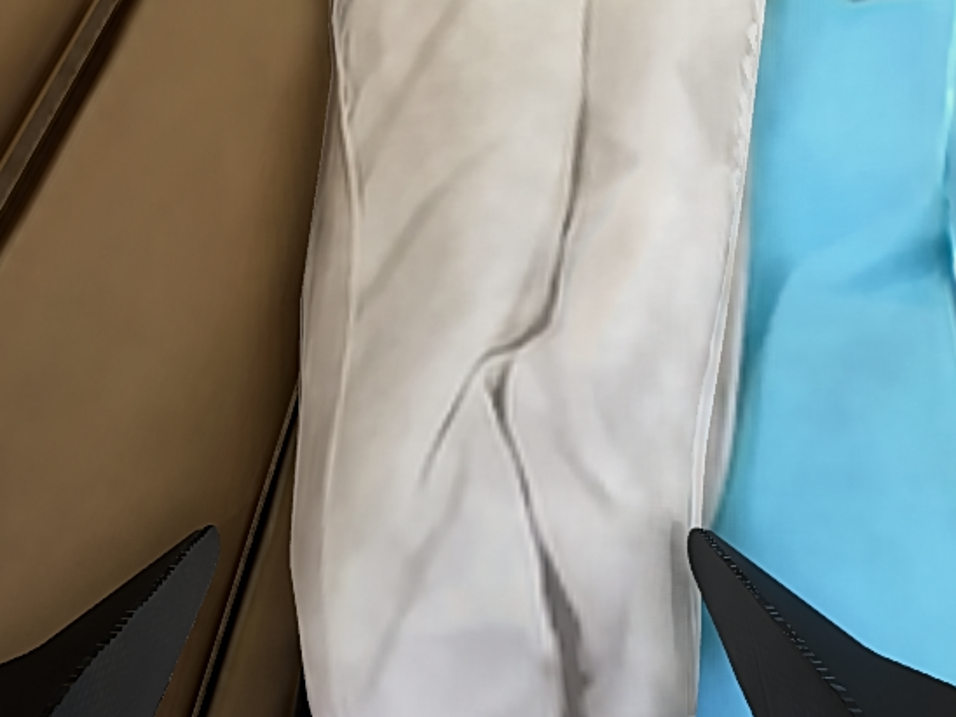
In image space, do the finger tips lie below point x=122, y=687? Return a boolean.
False

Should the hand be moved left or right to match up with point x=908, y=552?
right

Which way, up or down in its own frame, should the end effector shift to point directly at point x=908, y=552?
down

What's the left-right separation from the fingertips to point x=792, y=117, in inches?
right by 3.5

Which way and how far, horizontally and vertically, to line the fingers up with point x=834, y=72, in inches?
right by 4.0, then up by 3.1

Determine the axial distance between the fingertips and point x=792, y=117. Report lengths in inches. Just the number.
3.0

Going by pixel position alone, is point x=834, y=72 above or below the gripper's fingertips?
Above

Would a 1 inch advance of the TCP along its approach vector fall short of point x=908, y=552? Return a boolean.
False

